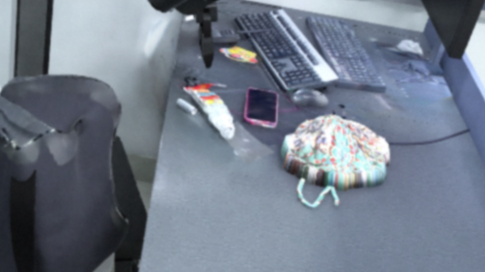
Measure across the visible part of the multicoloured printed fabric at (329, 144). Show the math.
Actual size ≈ 17.8 cm
Edges: (317, 117), (350, 189)
Size in pixels = √((350 − 317)² + (189 − 117)²) = 79 px
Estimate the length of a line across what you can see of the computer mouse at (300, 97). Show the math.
Actual size ≈ 10.1 cm
Edges: (287, 97), (325, 97)
Size in pixels = 325 − 287 = 38 px
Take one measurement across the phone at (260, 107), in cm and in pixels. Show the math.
Actual size ≈ 8.2 cm
Edges: (245, 105), (277, 110)
Size in pixels = √((277 − 245)² + (110 − 105)²) = 32 px
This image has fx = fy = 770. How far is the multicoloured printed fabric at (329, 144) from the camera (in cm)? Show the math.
Distance = focal length × actual size / size in pixels = 770 × 17.8 / 79 = 173.5 cm
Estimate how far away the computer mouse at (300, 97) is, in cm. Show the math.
Distance = focal length × actual size / size in pixels = 770 × 10.1 / 38 = 204.7 cm
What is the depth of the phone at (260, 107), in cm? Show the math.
Distance = focal length × actual size / size in pixels = 770 × 8.2 / 32 = 197.3 cm
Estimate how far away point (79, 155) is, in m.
1.693
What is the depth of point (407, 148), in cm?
189.7
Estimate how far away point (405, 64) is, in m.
2.319
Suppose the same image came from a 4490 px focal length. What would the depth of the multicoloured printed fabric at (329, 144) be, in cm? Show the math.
Distance = focal length × actual size / size in pixels = 4490 × 17.8 / 79 = 1011.7 cm
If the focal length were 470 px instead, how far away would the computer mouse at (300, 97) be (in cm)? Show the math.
Distance = focal length × actual size / size in pixels = 470 × 10.1 / 38 = 124.9 cm
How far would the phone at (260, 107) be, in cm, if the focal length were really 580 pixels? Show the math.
Distance = focal length × actual size / size in pixels = 580 × 8.2 / 32 = 148.6 cm
